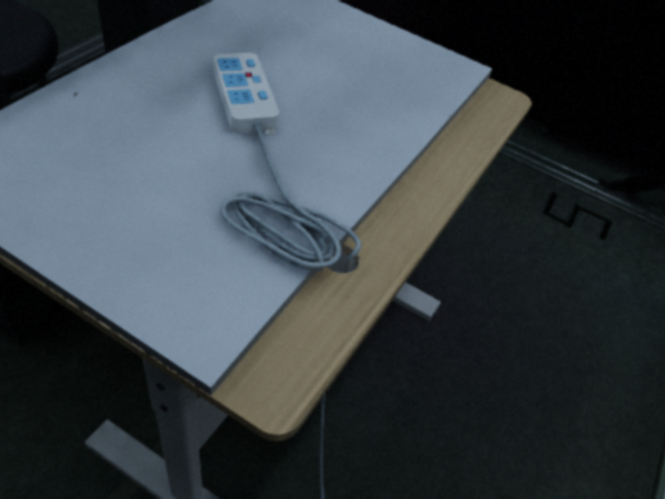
The grey coiled power cord seen at (301, 252): less than 390 mm from camera? (yes/no)
=> no
Which has more distance from the camera: point (514, 254) or the white power strip seen at (244, 103)?
=> point (514, 254)
What's nearer the camera in this picture, point (297, 171) or point (297, 71)?
=> point (297, 171)
How distant is the white power strip seen at (244, 103) from the grey coiled power cord seen at (301, 252), in millimeters?
=> 280 mm
Between point (286, 354) and point (504, 312), what's closest to the camera?
=> point (286, 354)
What's the depth to point (413, 384), in millimeters?
=> 1400 mm
What's the distance to point (157, 142) from the camera position, in millimeters?
=> 874 mm
